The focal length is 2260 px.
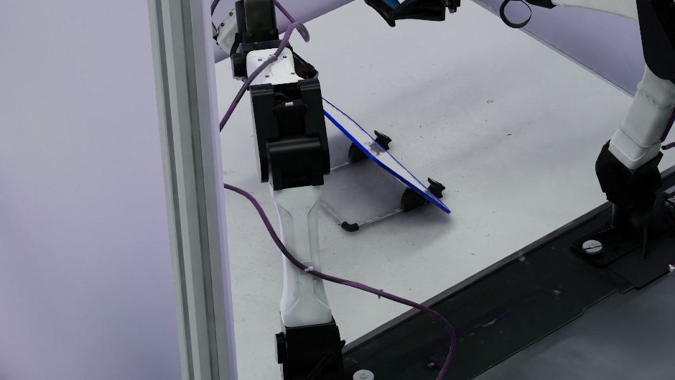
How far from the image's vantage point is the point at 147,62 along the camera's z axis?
2370 millimetres

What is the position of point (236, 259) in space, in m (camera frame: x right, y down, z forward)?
(-0.150, 0.103, 3.350)

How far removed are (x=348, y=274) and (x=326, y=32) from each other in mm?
652

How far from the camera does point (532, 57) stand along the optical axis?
3758 mm

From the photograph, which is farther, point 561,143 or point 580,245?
point 561,143

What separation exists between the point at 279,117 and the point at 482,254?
555mm

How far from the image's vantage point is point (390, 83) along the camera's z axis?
3.707 meters

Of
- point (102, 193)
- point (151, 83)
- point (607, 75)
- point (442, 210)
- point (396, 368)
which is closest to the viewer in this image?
point (151, 83)

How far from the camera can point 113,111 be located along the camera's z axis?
2483mm

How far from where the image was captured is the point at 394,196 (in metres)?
3.462

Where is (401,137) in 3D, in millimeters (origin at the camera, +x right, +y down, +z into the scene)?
(102, -83, 3585)

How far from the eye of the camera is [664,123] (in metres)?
3.213

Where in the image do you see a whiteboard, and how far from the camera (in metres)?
(329, 111), 3.407 metres

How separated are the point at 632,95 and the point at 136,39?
5.049ft

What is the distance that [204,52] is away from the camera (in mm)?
2253

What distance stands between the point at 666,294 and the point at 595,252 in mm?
123

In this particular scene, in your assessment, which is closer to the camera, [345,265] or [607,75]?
[345,265]

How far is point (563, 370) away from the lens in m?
3.132
